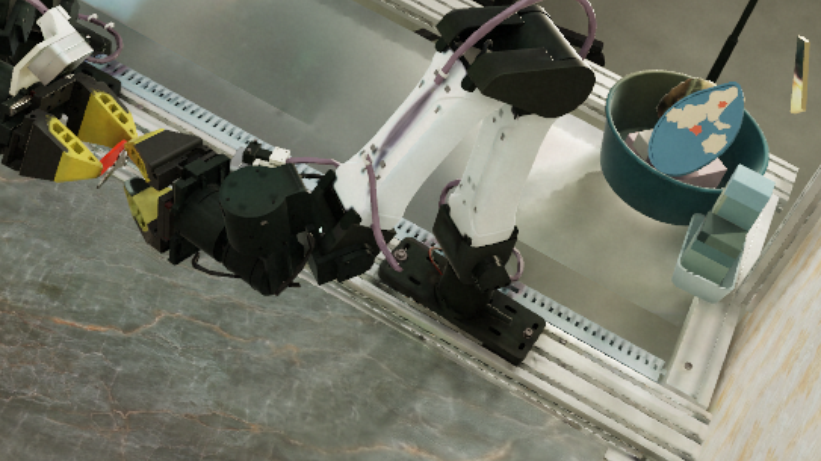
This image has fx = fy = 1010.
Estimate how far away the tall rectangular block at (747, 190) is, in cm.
131.7
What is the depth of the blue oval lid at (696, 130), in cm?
134.3
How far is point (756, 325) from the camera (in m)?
1.219
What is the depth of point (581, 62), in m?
0.903
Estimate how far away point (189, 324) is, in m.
1.069
